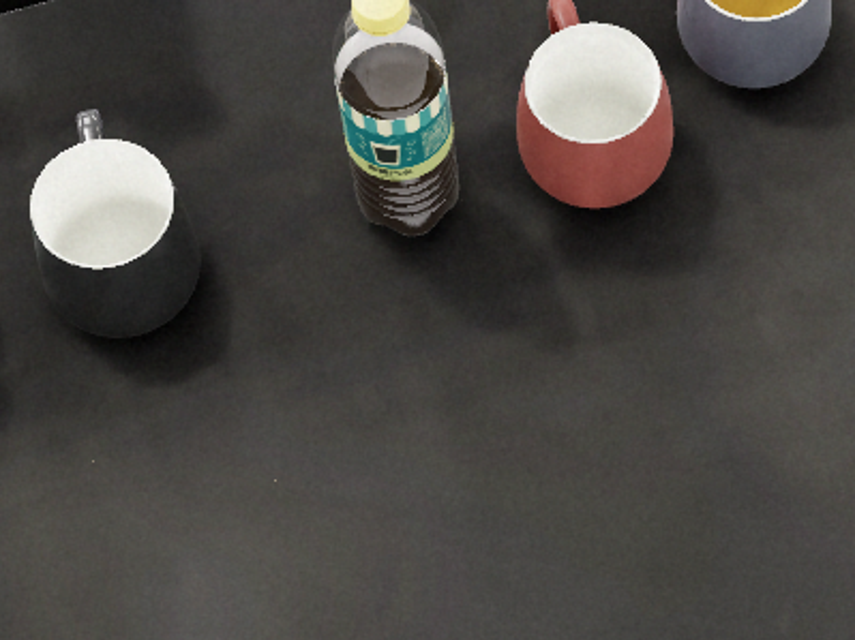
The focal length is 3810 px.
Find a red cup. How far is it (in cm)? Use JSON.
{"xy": [598, 123], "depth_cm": 226.9}
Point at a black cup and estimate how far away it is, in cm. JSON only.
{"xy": [112, 262], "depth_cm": 224.4}
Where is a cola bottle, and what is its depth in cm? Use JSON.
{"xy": [416, 157], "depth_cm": 214.9}
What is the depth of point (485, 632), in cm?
214.9
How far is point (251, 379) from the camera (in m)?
2.216
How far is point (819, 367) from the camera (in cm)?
220.6
